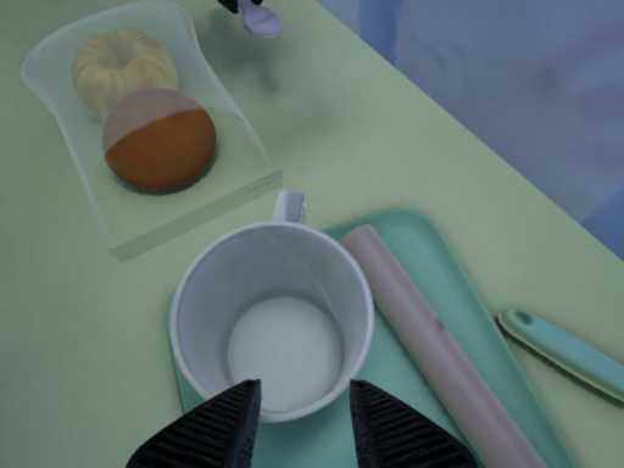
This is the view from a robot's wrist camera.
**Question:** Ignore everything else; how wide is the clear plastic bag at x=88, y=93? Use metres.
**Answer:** about 0.131 m

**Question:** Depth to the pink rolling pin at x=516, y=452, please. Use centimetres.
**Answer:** about 23.7 cm

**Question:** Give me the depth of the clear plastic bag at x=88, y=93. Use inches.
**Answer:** about 12.6 in

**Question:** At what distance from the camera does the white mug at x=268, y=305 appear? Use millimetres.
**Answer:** about 306 mm

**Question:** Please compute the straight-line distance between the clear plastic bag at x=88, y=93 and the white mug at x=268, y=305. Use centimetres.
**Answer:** about 21.6 cm

